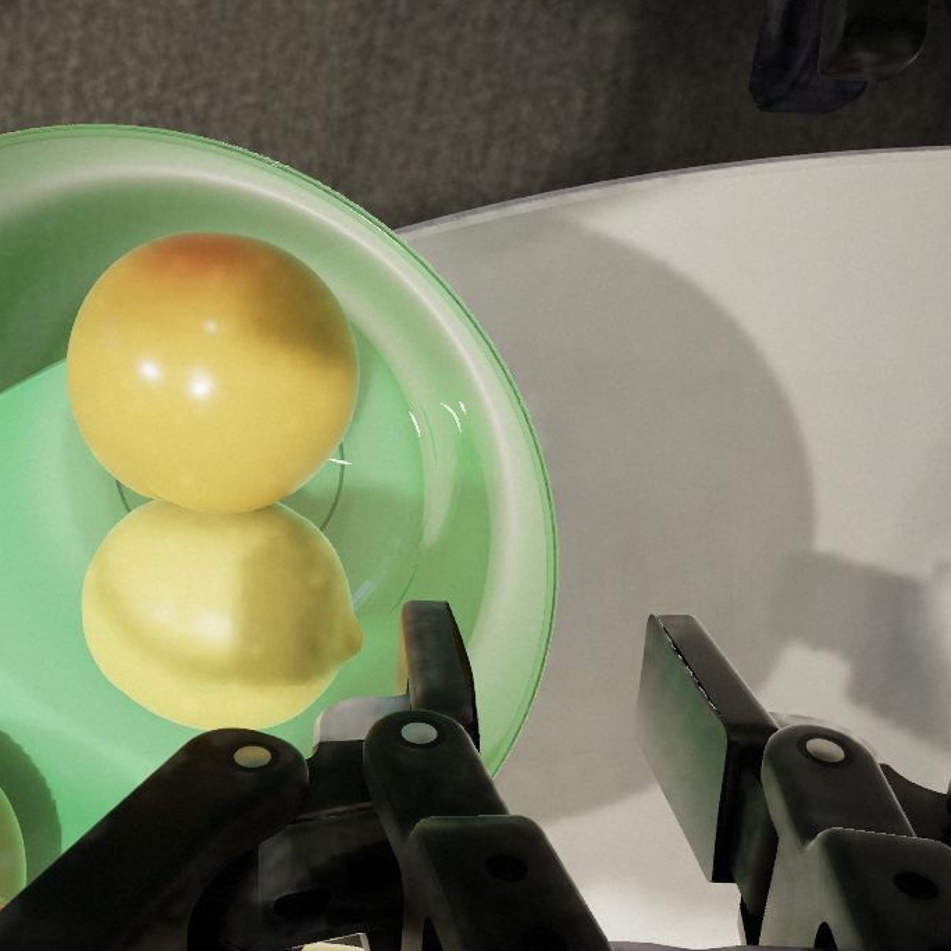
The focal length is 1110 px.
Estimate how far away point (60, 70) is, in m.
0.985
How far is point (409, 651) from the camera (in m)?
0.149
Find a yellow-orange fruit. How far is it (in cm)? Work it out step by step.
Position in the image: (182, 415)
Edge pixels: (71, 335), (355, 406)
Apparent span = sqrt((355 - 71)^2 + (406 - 335)^2) = 293 px
Actual span ≈ 5.8 cm
Depth = focal length * actual span / apparent span = 1110 * 5.8 / 293 = 22.0 cm
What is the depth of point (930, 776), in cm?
27.4
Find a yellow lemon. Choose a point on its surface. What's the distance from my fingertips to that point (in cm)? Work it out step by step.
Where the fingertips would meet: at (540, 660), depth ≈ 17.0 cm
Yellow lemon: at (285, 611), depth ≈ 23.0 cm
Forward = object depth - fingertip depth = 23.0 - 17.0 = 6.0 cm
Right of the fingertips ≈ -4.3 cm
Down from the fingertips ≈ 0.0 cm
Distance = sqrt(forward^2 + right^2 + down^2) = sqrt(6.0^2 + (-4.3)^2 + 0.0^2) = 7.4 cm
